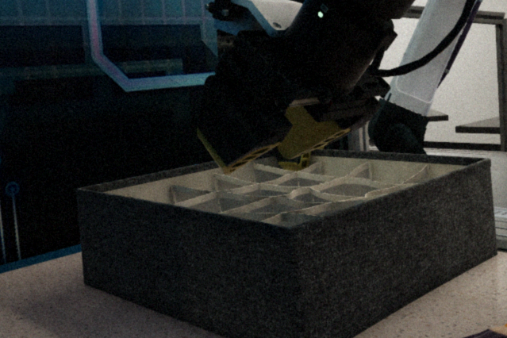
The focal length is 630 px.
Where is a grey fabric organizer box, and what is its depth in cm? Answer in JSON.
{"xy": [274, 230], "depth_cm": 44.7}
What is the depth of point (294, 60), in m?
0.392
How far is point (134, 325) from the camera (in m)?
0.551
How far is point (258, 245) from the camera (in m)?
0.465
